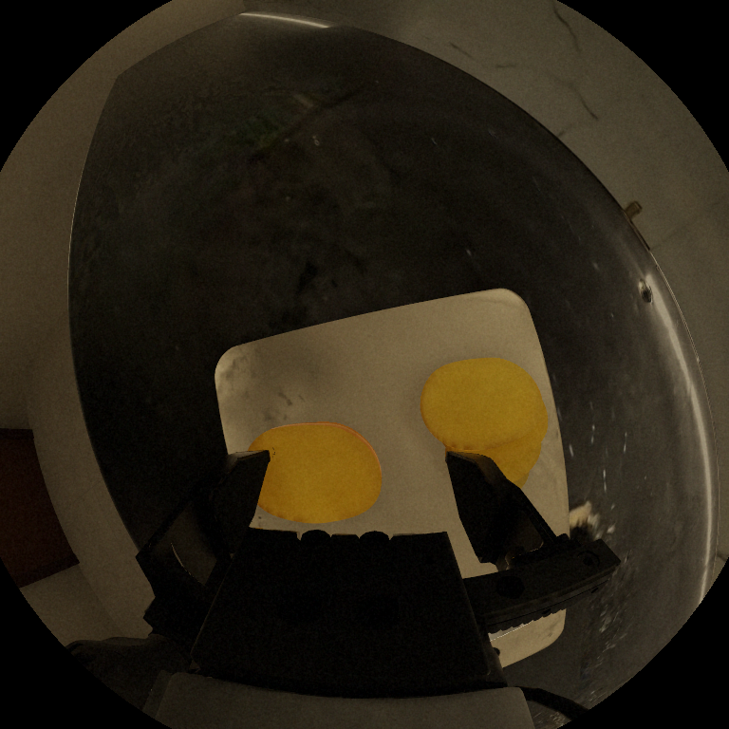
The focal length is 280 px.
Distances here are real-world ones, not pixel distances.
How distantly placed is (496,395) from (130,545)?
5.648ft

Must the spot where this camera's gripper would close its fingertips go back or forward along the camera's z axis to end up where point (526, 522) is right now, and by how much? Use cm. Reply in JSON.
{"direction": "back", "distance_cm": 6.3}

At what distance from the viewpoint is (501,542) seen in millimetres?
70

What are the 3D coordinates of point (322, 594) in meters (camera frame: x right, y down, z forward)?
(-0.006, 0.030, 0.029)

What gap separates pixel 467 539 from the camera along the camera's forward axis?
14.3 centimetres

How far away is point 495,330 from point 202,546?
0.181m

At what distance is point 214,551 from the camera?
7.1 centimetres

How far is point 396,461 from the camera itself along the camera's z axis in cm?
15.2

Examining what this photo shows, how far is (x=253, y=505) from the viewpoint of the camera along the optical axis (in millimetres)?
98

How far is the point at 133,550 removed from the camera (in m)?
0.879

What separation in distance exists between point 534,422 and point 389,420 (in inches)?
3.20

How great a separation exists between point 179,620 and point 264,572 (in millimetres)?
52

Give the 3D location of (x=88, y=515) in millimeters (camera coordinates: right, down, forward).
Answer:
(-1570, 862, 896)

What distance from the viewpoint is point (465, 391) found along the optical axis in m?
0.145

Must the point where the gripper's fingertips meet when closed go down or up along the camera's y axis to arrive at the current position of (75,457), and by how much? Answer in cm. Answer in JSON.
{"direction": "down", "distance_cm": 49.0}

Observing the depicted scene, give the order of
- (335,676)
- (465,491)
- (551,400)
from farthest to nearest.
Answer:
(551,400) → (465,491) → (335,676)

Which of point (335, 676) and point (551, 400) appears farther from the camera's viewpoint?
point (551, 400)

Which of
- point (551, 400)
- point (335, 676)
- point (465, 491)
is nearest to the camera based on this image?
point (335, 676)

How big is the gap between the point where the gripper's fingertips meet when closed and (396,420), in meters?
0.041

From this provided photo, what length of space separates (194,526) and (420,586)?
0.229ft

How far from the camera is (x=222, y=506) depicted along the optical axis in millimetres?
74

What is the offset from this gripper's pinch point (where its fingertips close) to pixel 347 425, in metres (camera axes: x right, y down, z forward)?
(-0.006, -0.008, 0.033)

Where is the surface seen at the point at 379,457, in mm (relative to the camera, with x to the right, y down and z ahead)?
(8, 51, 152)

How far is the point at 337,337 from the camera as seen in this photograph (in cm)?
16.3

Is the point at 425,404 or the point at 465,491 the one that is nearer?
the point at 465,491

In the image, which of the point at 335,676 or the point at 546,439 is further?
the point at 546,439

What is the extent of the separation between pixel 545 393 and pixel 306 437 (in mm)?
147
